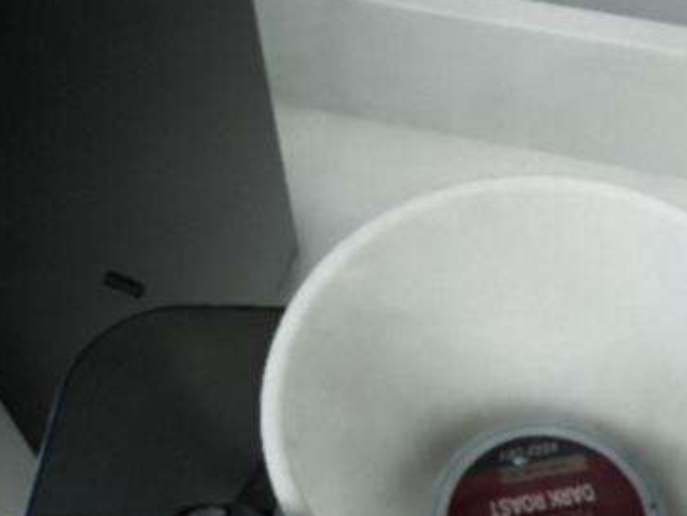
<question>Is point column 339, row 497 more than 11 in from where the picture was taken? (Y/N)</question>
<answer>N</answer>
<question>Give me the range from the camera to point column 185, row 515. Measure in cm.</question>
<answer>14.5 cm</answer>
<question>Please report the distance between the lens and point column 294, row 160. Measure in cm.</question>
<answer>68.9 cm</answer>
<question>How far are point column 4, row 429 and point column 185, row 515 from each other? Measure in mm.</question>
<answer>260 mm</answer>
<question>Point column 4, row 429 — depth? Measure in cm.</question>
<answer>38.6 cm</answer>
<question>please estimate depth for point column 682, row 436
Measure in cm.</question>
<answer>20.6 cm</answer>
